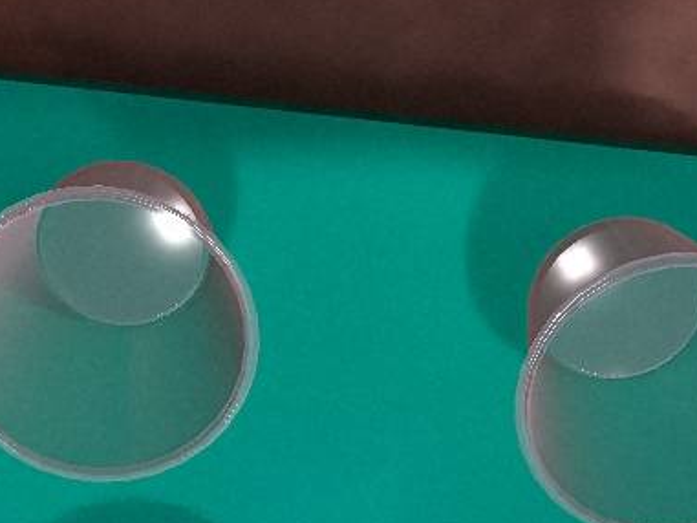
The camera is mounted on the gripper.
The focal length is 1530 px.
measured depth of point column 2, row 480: 23.9 cm.
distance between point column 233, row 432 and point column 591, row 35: 8.1 cm.
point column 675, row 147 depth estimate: 23.0 cm.
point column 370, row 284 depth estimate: 23.1 cm.
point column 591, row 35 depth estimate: 22.6 cm.
